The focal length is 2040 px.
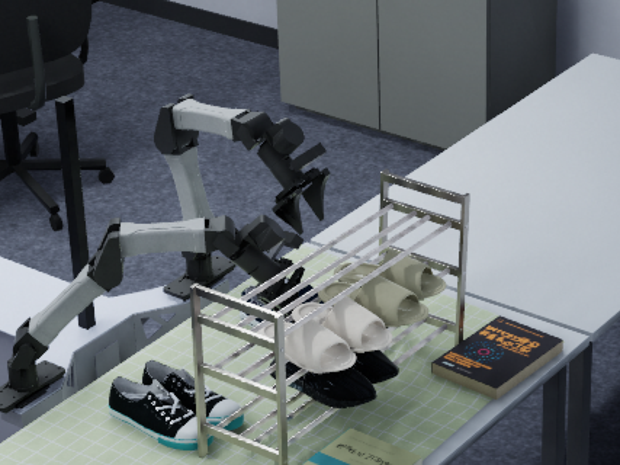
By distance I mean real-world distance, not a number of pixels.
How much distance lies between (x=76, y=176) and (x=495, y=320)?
1003 millimetres

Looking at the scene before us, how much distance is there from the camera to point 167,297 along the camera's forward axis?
4.84 meters

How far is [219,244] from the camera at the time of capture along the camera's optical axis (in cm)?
429.3

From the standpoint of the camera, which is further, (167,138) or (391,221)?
(391,221)

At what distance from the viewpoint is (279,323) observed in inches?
156.13

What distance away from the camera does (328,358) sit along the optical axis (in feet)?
13.62

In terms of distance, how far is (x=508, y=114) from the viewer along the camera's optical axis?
5675mm

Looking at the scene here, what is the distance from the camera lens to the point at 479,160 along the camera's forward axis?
5.43 metres

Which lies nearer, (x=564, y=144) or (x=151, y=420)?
(x=151, y=420)

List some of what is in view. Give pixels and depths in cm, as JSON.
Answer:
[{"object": "black canvas shoe", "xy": [131, 398], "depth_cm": 440.4}, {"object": "metal shoe rack", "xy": [385, 201], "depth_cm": 453.0}, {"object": "black book", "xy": [484, 359], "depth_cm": 448.6}]

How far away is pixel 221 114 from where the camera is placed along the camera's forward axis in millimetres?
4601

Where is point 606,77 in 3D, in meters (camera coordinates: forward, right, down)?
(5.867, 0.853, -0.445)

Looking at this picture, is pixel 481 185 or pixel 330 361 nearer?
pixel 330 361

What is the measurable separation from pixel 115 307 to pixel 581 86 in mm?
1703

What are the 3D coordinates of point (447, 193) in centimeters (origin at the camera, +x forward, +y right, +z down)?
(441.3, 29.9, -8.3)

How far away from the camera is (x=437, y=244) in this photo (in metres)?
5.02

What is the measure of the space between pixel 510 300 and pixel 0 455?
126.4 cm

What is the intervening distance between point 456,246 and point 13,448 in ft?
4.23
